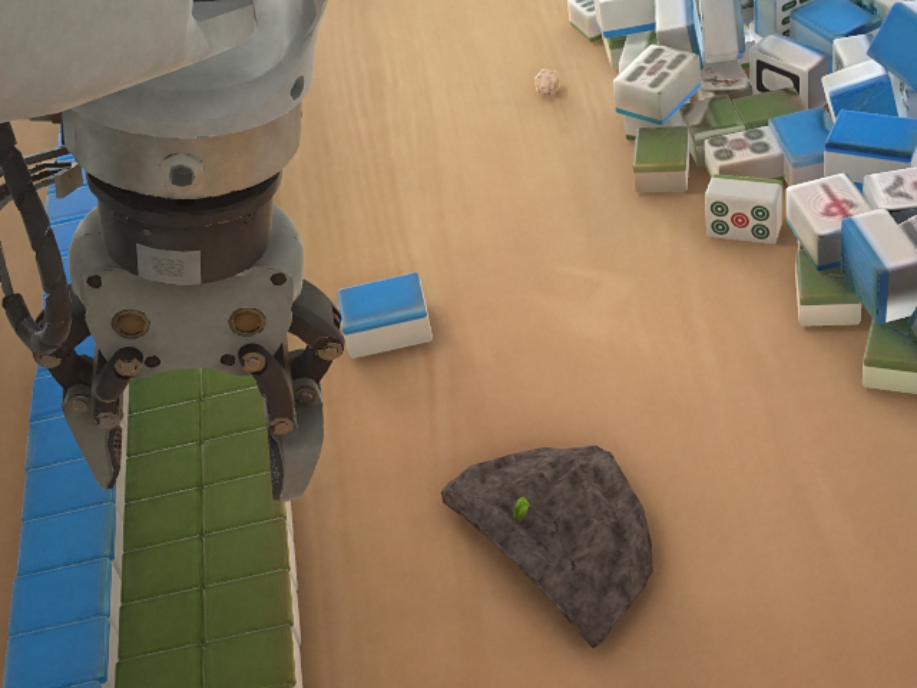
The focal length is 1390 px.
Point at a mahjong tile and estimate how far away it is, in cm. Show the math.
Pixel: (821, 217)
Edge pixels: (796, 236), (862, 196)
Apparent size = √((862 − 796)² + (236 − 196)²) = 77 px
Physical size ≈ 3.6 cm
Distance = focal length × physical size ÷ apparent size = 1390 × 3.6 ÷ 77 = 65.0 cm
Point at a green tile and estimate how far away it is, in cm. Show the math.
Pixel: (188, 607)
Edge pixels: (119, 631), (204, 615)
Apparent size = √((204 − 119)² + (631 − 615)²) = 86 px
Physical size ≈ 3.6 cm
Distance = focal length × physical size ÷ apparent size = 1390 × 3.6 ÷ 86 = 58.2 cm
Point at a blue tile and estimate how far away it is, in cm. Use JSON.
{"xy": [95, 576], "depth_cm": 59.9}
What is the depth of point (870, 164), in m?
0.693
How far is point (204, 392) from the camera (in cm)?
67.6
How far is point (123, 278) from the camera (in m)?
0.459
